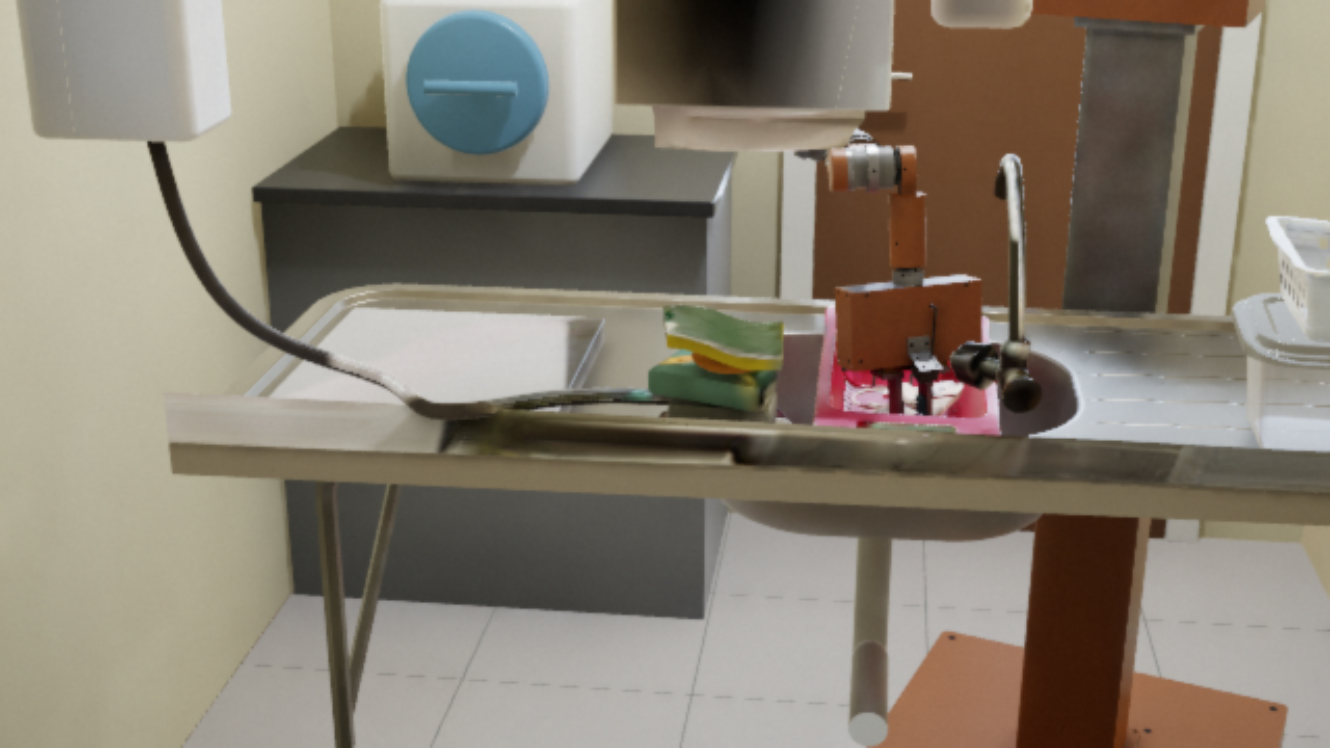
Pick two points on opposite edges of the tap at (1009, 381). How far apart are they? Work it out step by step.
Physical size: about 7.3 cm
Edges: (1001, 344), (1017, 413)
Apparent size = sqrt((1017 - 1001)^2 + (413 - 344)^2) = 71 px
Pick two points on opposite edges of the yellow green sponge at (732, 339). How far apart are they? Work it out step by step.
Physical size: about 12.1 cm
Edges: (665, 325), (783, 350)
Apparent size = sqrt((783 - 665)^2 + (350 - 325)^2) = 121 px
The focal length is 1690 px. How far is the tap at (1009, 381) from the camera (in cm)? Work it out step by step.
Distance = focal length * physical size / apparent size = 1690 * 7.3 / 71 = 173.8 cm
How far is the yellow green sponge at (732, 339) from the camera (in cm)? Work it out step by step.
Distance = focal length * physical size / apparent size = 1690 * 12.1 / 121 = 169.0 cm
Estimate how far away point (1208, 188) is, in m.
3.481
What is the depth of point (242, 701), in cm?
314.0
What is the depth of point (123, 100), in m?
1.634
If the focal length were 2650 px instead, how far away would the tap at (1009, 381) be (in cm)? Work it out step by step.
Distance = focal length * physical size / apparent size = 2650 * 7.3 / 71 = 272.5 cm
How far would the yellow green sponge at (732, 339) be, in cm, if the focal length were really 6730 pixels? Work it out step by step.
Distance = focal length * physical size / apparent size = 6730 * 12.1 / 121 = 673.0 cm
